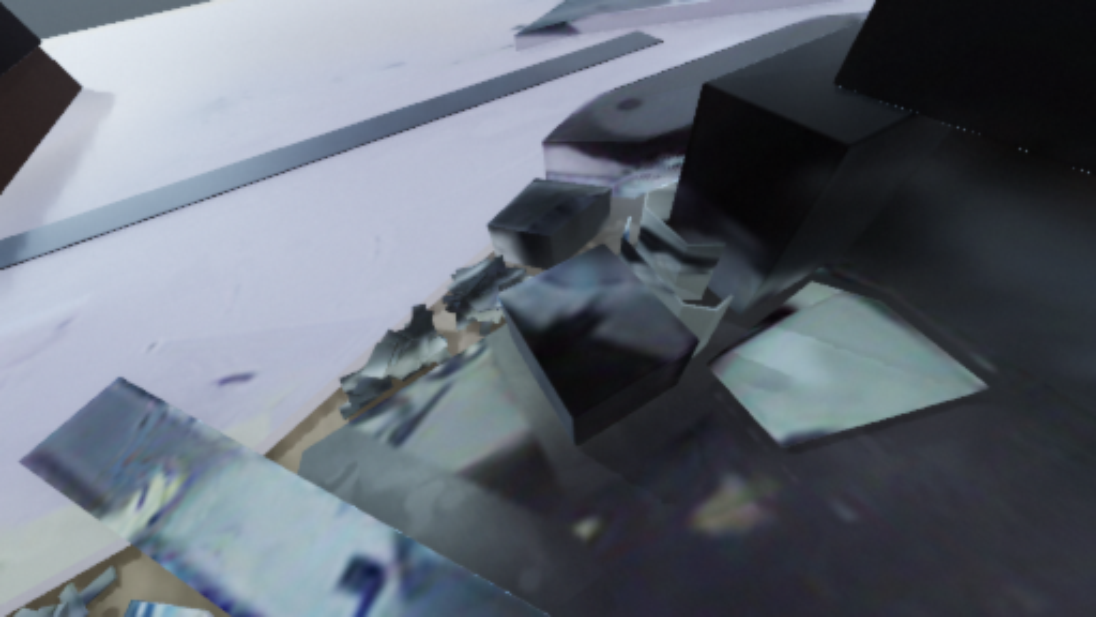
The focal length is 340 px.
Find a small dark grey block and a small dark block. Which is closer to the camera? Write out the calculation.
Small dark grey block: pixel (536, 234), depth ≈ 11.7 cm
Small dark block: pixel (609, 360), depth ≈ 7.3 cm
Compare the depths: 7.3 < 11.7
Answer: small dark block
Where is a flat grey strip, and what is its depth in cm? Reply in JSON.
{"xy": [409, 114], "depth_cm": 20.7}
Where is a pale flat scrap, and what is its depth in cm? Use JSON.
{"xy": [823, 386], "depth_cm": 8.7}
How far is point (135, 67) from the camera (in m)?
0.323
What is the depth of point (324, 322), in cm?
12.1
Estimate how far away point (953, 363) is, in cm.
8.8
